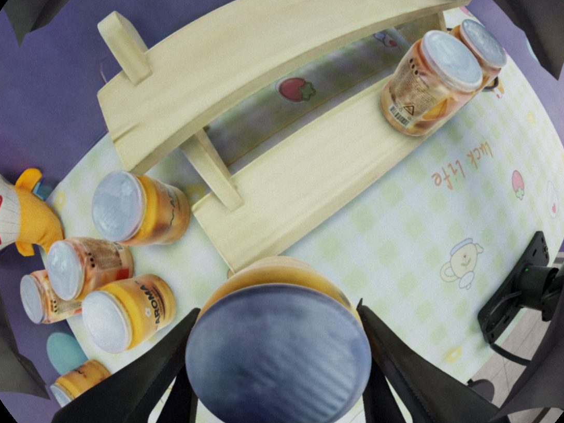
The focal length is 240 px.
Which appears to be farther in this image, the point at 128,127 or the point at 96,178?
the point at 96,178

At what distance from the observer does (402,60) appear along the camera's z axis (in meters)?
0.151

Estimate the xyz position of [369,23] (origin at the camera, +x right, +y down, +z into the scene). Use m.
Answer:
(0.060, -0.129, 0.120)

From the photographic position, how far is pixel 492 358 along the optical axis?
88.4 cm

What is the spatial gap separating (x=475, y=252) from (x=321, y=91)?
0.283 meters

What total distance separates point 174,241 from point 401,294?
0.254m

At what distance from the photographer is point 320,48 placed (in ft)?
0.401

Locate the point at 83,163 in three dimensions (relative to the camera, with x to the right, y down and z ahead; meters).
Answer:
(-0.282, -0.066, 0.251)

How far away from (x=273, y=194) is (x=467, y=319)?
0.300 meters

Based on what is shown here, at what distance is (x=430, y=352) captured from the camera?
0.734 ft

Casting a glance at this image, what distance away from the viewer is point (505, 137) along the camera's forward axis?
0.249 m

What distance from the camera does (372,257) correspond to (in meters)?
0.237

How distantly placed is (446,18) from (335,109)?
1.273 ft

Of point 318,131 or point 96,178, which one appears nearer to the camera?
point 318,131

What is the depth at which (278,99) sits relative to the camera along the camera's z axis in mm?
254

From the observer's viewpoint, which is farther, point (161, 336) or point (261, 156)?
point (161, 336)

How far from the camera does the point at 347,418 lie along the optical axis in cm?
21.7
